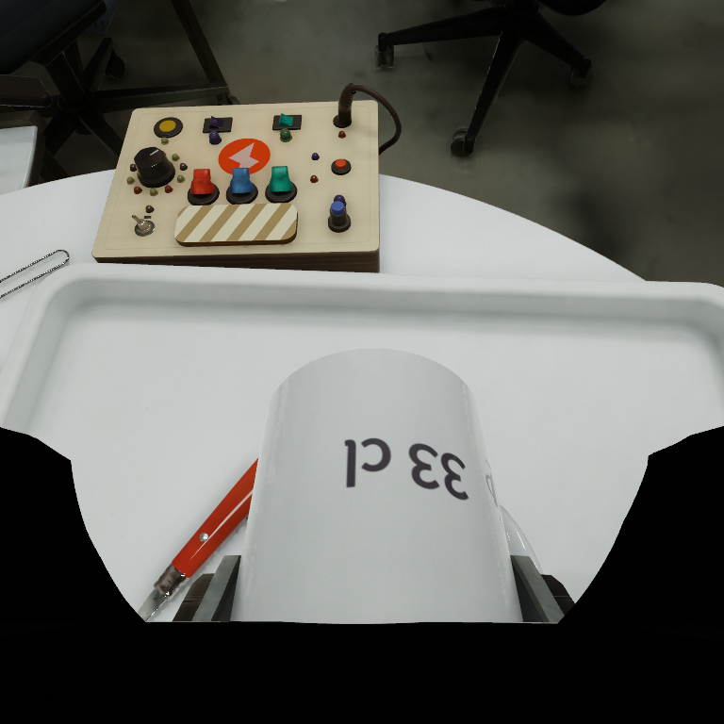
<question>Report the depth value at the spot at column 151, row 70.
(a) 169 cm (b) 101 cm</question>
<answer>(a) 169 cm</answer>
<question>Is the gap between the camera and the red-handled spoon seen at column 181, row 563 smaller than 59 cm?
(a) No (b) Yes</question>
<answer>(b) Yes</answer>
<question>Estimate the camera's range to the desk chair seen at column 513, row 29.
(a) 145 cm (b) 419 cm (c) 85 cm (d) 246 cm</question>
<answer>(a) 145 cm</answer>
